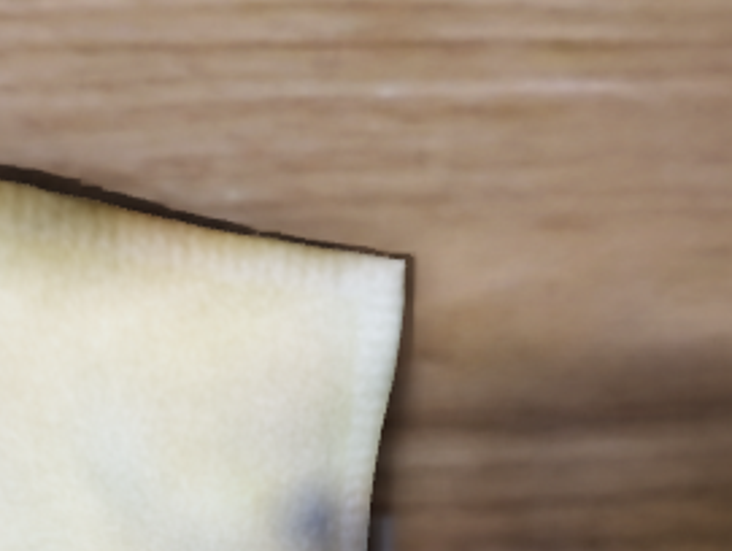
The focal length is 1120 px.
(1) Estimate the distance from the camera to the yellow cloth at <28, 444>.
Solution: approx. 6.5in
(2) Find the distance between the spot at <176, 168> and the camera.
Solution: approx. 7.2in
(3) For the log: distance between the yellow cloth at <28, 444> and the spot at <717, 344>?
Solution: approx. 4.4in
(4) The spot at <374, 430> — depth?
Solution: approx. 6.9in
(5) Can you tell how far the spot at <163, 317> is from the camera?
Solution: approx. 6.7in
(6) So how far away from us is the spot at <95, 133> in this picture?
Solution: approx. 7.2in
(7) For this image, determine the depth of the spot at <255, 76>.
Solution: approx. 7.3in
